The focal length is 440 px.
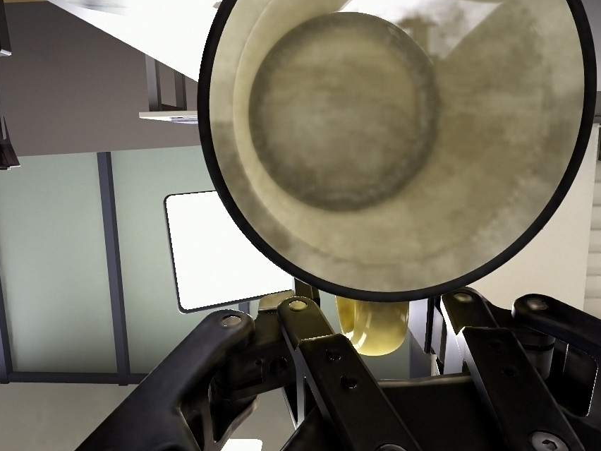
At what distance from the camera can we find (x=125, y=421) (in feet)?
0.276

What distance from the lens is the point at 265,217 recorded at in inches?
4.38

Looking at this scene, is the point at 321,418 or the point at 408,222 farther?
the point at 408,222

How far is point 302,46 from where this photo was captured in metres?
0.170

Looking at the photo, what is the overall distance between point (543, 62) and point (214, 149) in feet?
0.283

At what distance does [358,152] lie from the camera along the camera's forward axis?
18.2cm

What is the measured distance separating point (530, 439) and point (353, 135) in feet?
0.426

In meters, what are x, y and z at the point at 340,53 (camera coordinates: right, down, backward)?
(0.016, -0.069, -0.172)

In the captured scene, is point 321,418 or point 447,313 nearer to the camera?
point 321,418

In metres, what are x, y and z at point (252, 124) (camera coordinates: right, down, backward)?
(-0.019, -0.040, -0.173)

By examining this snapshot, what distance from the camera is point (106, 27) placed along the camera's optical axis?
269mm

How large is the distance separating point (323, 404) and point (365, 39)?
0.462ft

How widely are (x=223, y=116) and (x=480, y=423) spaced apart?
0.279ft

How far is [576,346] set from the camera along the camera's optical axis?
11.0cm

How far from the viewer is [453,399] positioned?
9.1 cm

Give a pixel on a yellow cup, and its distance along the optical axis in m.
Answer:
[374,60], 0.174 m

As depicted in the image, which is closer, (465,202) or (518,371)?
(518,371)

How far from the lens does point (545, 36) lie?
0.351 ft
